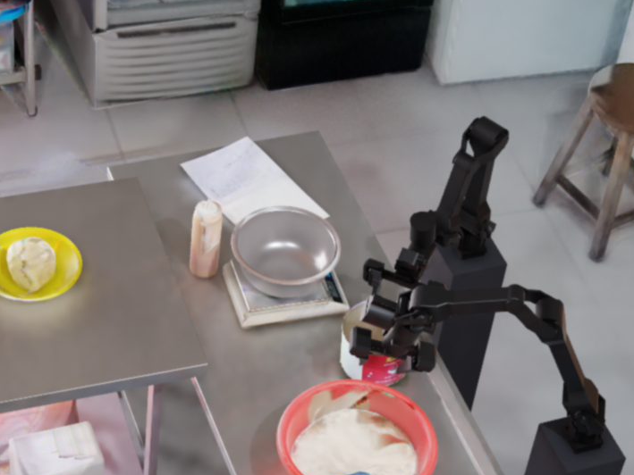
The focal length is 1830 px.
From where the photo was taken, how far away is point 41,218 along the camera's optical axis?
4105 mm

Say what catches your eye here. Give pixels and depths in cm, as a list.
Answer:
- wooden stool [626, 105]: 524.9 cm
- red plastic bowl [393, 407]: 379.6 cm
- steel mixing bowl [276, 240]: 414.1 cm
- metal rail [467, 437]: 386.6 cm

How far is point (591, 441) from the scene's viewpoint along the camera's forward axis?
3.878 metres

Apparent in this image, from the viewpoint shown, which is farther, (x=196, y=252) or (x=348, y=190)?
(x=348, y=190)

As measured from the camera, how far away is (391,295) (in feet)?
13.671

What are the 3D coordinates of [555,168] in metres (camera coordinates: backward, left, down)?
(-5.505, -0.719, -0.209)

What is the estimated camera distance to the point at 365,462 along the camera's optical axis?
12.360ft

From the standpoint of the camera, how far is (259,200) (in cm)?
433.0

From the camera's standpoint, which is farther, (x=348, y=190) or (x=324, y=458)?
(x=348, y=190)

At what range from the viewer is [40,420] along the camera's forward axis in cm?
421.2

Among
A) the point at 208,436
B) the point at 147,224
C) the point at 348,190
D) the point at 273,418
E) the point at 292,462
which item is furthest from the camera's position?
the point at 208,436

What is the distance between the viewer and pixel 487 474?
379.8cm

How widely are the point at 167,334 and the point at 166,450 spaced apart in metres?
0.861

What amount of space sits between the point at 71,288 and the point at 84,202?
274 mm

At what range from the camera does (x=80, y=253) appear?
4040mm

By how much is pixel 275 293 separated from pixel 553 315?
0.663 meters

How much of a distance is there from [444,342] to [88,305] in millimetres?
936

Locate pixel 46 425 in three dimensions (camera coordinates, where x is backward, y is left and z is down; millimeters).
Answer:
(-4225, 625, 436)
